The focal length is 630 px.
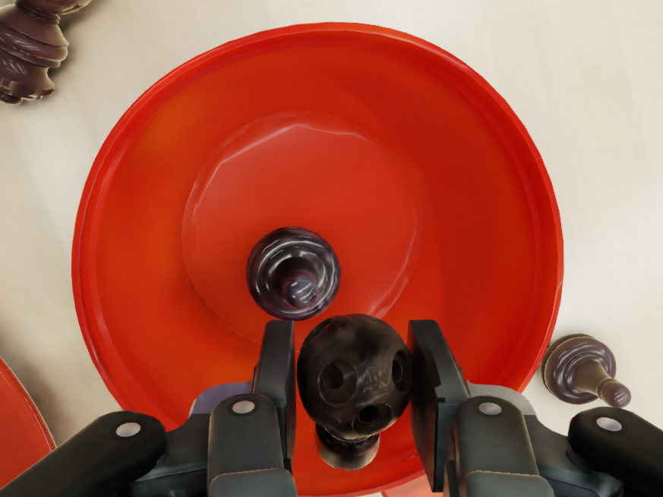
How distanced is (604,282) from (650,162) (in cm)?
5.4

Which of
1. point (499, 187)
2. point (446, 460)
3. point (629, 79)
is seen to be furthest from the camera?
point (629, 79)

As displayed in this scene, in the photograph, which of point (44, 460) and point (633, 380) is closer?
point (44, 460)

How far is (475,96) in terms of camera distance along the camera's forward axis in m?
0.181

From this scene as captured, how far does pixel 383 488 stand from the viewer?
19.0 cm

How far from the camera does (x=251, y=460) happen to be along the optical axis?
3.70 inches

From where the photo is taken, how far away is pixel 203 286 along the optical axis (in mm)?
251

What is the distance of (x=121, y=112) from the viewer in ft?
0.776

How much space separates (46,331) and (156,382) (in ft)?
0.244

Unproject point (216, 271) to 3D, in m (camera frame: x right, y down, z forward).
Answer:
(-0.046, 0.009, 0.251)

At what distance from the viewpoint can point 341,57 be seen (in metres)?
0.198

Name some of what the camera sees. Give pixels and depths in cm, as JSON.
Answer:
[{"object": "dark pawn", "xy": [298, 292], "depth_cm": 21.4}]

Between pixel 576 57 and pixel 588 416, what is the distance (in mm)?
191

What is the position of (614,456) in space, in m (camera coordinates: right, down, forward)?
(0.044, 0.032, 0.099)

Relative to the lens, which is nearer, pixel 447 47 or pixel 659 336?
pixel 447 47

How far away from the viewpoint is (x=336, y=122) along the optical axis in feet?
0.811

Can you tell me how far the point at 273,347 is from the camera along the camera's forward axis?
13.6 centimetres

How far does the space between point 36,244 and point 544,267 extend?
184 millimetres
